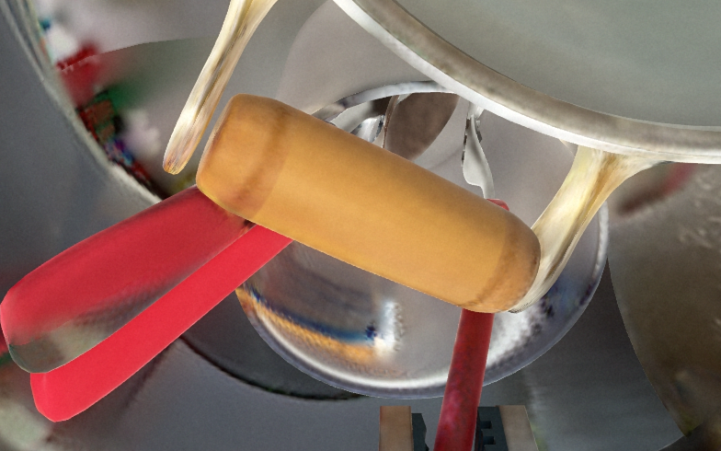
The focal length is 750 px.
(1) Give me the depth of the red handled cutlery seen at x=135, y=257.
Solution: 13.3 cm
(2) I'd like the distance from the camera to the pot seen at x=478, y=257.
Solution: 14.5 cm
(3) Camera-to-point x=440, y=356 range?
Solution: 20.7 cm
(4) Straight-line distance, the red handled cutlery seen at x=135, y=257 to the pot seen at x=478, y=257?
Solution: 6.4 cm
